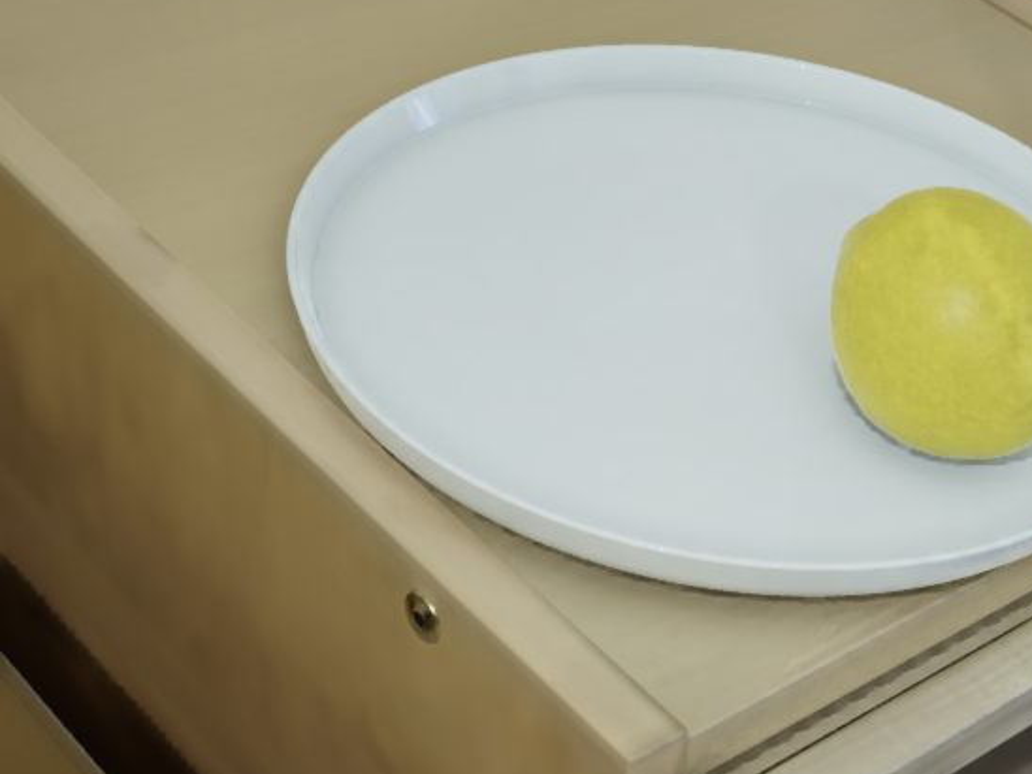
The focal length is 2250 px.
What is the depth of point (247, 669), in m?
0.675
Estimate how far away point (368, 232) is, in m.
0.671
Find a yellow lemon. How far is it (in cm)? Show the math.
Pixel: (974, 289)
Edge pixels: (924, 188), (984, 459)
Size in pixels = sqrt((984 - 924)**2 + (459 - 188)**2) = 278 px
Physical size ~ 7.5 cm
Depth = focal length * physical size / size in pixels = 2250 * 7.5 / 278 = 60.7 cm
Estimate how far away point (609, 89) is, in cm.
75.5
